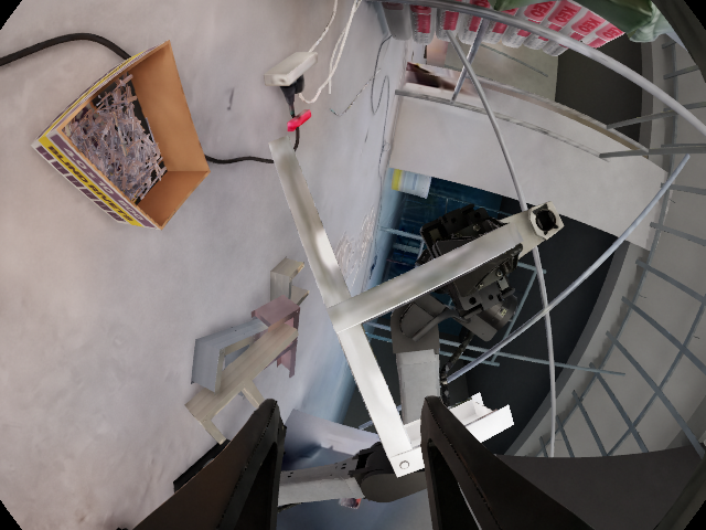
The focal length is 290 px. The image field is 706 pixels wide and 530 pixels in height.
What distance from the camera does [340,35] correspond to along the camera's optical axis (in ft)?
1.919

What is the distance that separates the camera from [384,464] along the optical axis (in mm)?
354

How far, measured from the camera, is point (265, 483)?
0.070 meters

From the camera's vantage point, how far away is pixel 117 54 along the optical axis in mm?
149

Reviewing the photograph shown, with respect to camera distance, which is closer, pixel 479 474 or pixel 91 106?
pixel 479 474

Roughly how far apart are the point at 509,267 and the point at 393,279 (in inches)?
5.20

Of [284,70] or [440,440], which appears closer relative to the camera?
[440,440]

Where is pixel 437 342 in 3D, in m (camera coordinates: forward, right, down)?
(0.331, 0.101, 0.093)

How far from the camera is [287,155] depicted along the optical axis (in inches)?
7.59

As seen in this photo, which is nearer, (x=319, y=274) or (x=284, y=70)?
(x=319, y=274)

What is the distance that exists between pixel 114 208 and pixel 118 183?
0.080ft

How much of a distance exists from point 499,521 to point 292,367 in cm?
67.6

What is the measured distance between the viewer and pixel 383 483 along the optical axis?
12.99 inches

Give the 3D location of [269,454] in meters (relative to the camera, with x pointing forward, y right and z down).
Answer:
(0.076, -0.026, 0.060)

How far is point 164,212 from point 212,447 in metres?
0.525

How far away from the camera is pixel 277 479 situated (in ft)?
0.243

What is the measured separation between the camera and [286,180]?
0.188 m
